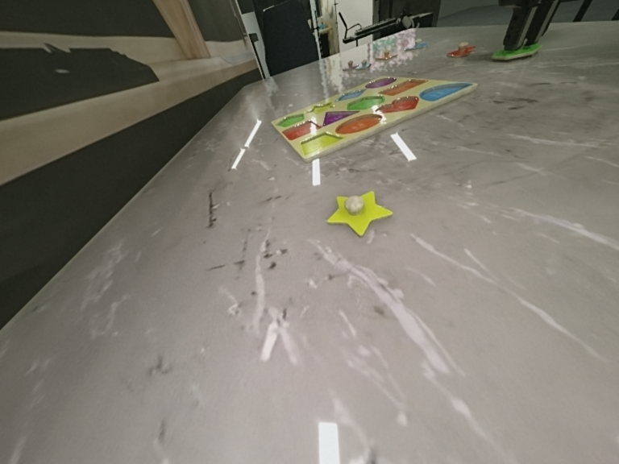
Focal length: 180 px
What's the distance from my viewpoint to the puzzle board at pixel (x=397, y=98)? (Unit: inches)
It's roughly 9.5 inches from the lens.
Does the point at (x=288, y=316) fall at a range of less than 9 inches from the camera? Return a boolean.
true
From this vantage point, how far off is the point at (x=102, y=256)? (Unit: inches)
It's roughly 7.0 inches from the lens.
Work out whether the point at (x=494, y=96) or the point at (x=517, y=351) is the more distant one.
That would be the point at (x=494, y=96).
